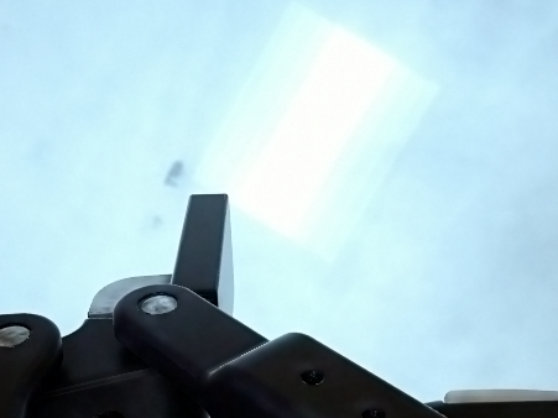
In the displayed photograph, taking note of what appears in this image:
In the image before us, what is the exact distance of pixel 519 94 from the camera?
0.244 meters

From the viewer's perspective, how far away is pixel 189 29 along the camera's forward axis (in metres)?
0.255

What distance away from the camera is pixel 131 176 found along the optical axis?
0.267 metres

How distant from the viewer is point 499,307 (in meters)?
0.258

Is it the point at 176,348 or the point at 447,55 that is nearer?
the point at 176,348

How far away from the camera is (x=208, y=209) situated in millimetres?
147

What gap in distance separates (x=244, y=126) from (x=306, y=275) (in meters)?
0.050

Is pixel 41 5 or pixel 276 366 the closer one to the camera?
pixel 276 366

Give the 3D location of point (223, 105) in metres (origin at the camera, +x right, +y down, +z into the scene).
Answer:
(-0.017, -0.031, 0.258)

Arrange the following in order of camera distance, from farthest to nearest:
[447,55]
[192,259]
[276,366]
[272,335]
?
[272,335] > [447,55] > [192,259] > [276,366]

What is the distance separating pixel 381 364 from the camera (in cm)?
26.7

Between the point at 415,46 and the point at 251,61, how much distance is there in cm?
4.9

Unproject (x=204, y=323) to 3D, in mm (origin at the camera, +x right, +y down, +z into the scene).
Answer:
(-9, 15, 108)

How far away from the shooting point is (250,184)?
0.262 m

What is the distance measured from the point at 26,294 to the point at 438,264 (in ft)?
0.439

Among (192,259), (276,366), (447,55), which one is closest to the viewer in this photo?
(276,366)

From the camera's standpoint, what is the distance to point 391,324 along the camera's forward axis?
26.4 cm

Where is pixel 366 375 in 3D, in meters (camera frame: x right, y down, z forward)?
(0.009, 0.018, 0.091)

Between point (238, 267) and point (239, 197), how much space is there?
2.3 cm

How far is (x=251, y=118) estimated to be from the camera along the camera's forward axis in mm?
258

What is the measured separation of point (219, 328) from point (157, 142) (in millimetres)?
163

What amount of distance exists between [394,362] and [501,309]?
37 millimetres

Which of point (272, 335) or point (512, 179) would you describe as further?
point (272, 335)
